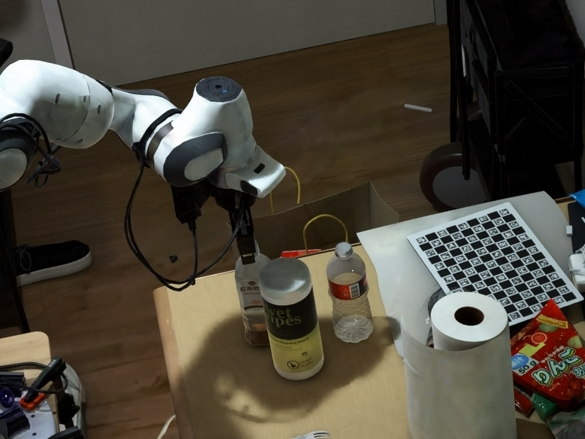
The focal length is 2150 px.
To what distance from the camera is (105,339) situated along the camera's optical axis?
15.661 ft

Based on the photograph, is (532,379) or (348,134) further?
(348,134)

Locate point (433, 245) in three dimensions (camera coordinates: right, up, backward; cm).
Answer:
(24.6, -4.5, -375.1)

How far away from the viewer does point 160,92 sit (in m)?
3.356

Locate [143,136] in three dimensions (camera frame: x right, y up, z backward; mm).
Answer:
(-229, 127, -3287)

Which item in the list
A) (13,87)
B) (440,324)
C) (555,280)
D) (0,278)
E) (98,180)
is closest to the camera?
(13,87)

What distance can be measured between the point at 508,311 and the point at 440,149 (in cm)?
126.9

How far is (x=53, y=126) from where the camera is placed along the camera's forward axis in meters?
3.050

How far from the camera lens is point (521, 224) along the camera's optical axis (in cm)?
377.0

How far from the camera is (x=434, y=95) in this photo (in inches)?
206.45

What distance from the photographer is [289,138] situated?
5191 mm

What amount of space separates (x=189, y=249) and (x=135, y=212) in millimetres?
194

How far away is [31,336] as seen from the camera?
12.047 feet

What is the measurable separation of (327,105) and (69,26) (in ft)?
2.161

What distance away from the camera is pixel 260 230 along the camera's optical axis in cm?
451.0

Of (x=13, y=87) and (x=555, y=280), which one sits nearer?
(x=13, y=87)

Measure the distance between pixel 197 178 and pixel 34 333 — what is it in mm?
555
